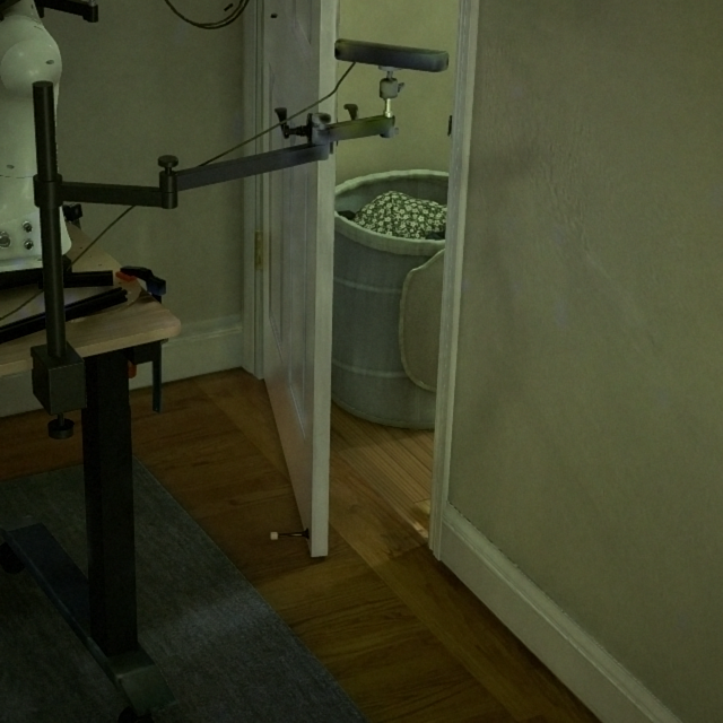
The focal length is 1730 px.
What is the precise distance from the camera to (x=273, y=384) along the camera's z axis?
4.054m

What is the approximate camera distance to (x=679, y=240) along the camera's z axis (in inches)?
105.55

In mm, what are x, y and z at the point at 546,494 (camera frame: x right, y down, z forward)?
(339, 243, 3178)

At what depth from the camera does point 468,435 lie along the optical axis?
3395 millimetres

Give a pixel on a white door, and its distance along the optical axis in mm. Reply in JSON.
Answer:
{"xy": [292, 282], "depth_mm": 3658}

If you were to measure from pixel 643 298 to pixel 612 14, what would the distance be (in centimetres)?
45.4

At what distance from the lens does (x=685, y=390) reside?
2.743 m

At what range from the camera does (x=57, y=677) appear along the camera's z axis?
3190mm

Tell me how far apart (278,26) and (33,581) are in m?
1.244

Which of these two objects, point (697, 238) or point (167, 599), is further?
point (167, 599)

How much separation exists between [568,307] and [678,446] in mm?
343

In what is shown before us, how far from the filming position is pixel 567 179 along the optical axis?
291.9 centimetres

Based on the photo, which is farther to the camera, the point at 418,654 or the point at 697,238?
the point at 418,654

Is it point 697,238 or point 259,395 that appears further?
point 259,395

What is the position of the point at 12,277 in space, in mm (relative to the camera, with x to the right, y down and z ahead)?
(-558, -135, 2774)

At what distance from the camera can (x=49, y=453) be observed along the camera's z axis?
3921 mm

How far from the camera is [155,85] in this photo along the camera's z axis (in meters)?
3.897

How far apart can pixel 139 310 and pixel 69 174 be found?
3.973ft
